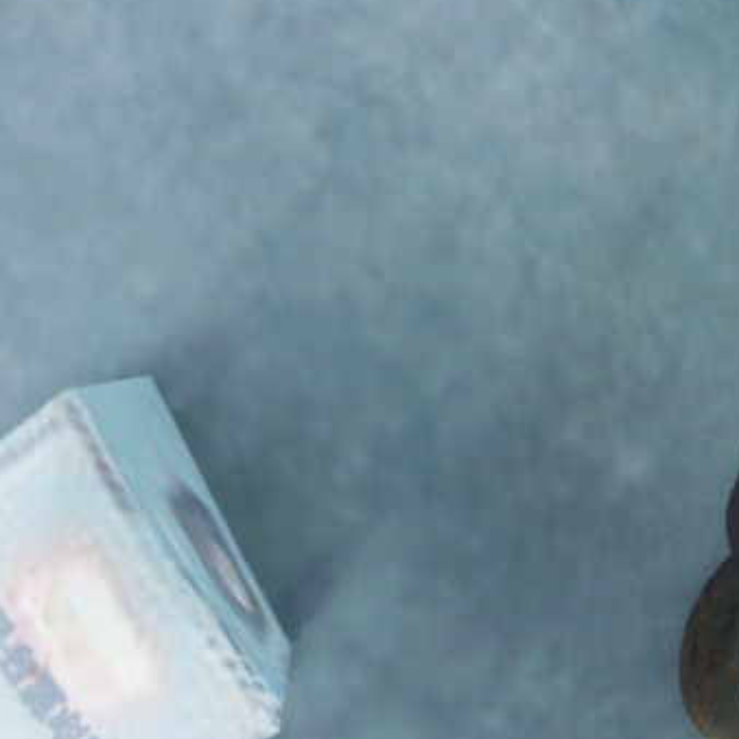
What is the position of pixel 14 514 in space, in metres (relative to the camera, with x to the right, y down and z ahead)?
(-0.066, 0.028, 0.145)

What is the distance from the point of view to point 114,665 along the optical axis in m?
0.148

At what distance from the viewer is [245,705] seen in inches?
5.94

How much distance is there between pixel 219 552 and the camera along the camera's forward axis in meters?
0.205

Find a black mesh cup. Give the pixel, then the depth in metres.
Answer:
(709, 617), 0.244 metres

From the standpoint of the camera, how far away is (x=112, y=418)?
6.58 inches

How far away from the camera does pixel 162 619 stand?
0.149 metres

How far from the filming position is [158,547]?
14.9 centimetres

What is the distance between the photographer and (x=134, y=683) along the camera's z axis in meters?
0.149

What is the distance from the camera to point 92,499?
0.147 metres

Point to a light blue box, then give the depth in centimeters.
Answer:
(79, 508), 14.7 centimeters
